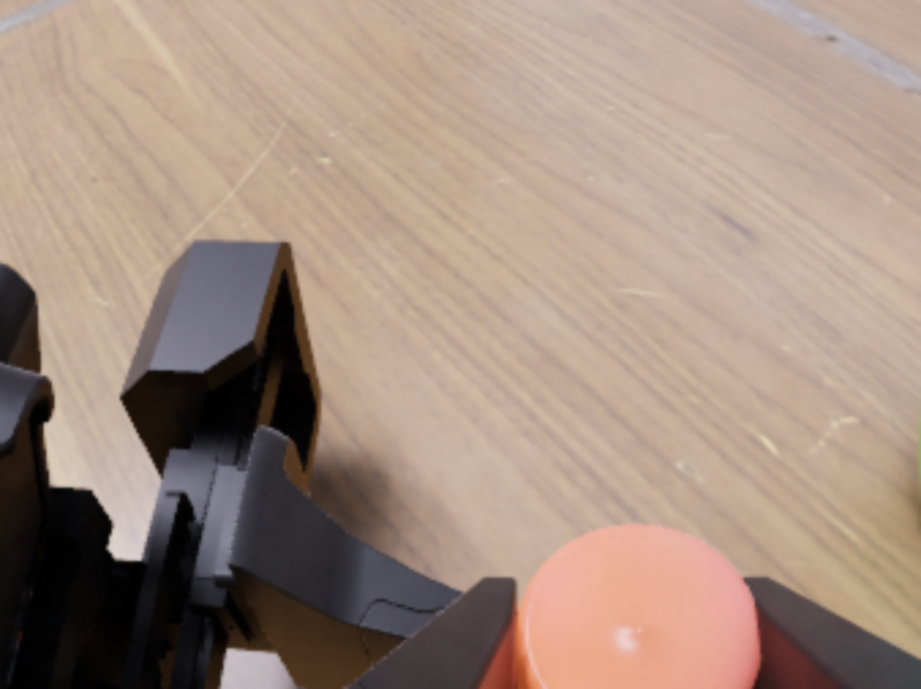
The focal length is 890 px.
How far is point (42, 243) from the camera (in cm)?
28.7
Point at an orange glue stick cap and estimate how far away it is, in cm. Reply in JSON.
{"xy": [666, 654], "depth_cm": 9.0}
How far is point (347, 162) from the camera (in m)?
0.309
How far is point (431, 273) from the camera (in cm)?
27.4
